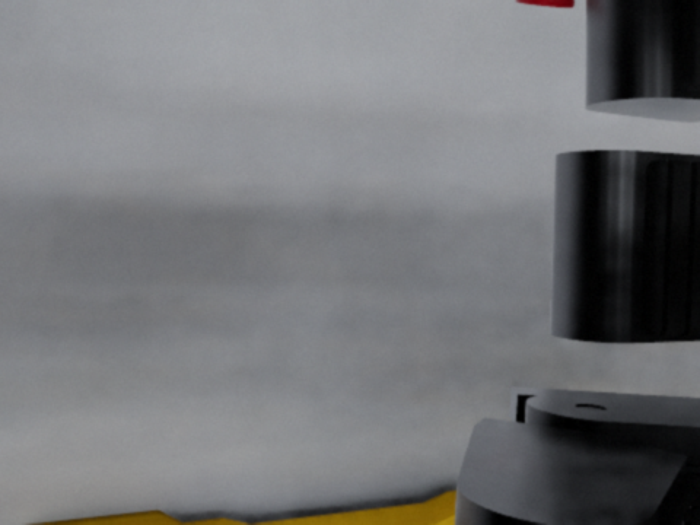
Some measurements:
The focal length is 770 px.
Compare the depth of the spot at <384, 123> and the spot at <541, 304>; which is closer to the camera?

the spot at <384, 123>

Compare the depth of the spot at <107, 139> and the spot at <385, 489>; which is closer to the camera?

the spot at <107, 139>

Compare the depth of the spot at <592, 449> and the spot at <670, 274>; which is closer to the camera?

the spot at <592, 449>

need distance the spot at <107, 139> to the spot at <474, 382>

approximately 170 mm

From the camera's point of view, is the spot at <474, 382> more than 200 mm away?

yes

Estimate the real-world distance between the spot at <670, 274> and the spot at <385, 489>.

approximately 250 mm

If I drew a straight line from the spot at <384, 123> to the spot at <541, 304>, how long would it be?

approximately 104 mm

